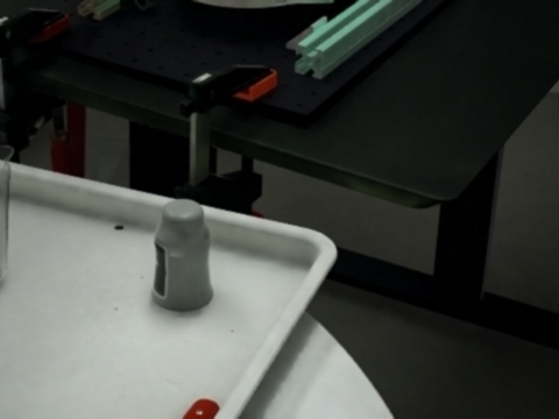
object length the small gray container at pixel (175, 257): 3.1 inches
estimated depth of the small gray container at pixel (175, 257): 34.2 inches
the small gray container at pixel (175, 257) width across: 1.4 inches
